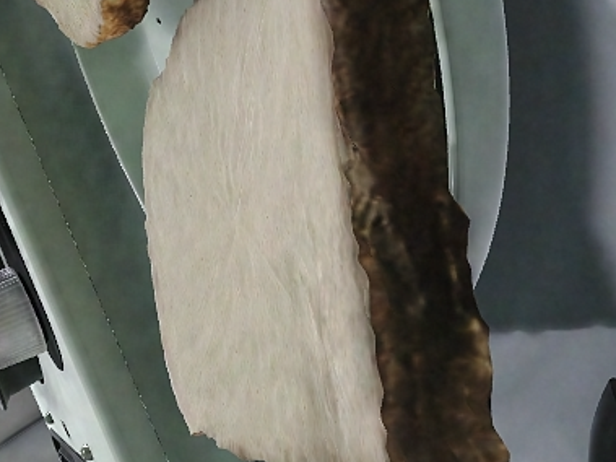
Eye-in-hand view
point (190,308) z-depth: 0.199m
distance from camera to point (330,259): 0.123m
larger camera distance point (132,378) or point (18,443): Point (18,443)
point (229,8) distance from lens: 0.158m
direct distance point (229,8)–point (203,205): 0.045m
